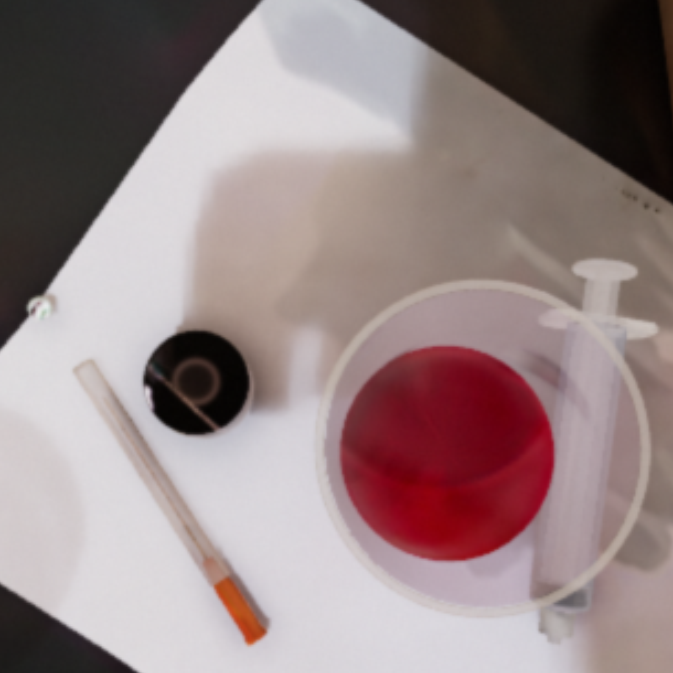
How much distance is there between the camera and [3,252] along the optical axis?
0.857ft

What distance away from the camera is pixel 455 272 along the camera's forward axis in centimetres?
26.6

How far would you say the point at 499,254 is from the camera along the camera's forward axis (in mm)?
268

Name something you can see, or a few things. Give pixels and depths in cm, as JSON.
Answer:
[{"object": "clear plastic syringe", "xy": [605, 292], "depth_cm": 25.6}, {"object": "black cap", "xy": [206, 382], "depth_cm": 23.6}]

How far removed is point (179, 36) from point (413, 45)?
0.244ft

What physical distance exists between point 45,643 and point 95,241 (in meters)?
0.123

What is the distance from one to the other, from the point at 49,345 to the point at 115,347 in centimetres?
2.0

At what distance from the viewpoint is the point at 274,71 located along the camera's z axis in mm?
274

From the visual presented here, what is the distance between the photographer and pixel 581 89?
0.280 m

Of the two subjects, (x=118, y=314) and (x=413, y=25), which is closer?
(x=118, y=314)

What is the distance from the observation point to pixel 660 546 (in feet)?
0.835

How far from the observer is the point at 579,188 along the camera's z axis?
273mm

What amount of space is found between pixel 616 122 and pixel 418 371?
0.122m

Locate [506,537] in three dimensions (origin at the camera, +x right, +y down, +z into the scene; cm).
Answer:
(4.3, 5.1, 20.9)

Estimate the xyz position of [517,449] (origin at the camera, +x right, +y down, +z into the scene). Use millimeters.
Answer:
(46, 29, 213)

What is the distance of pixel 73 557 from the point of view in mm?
245
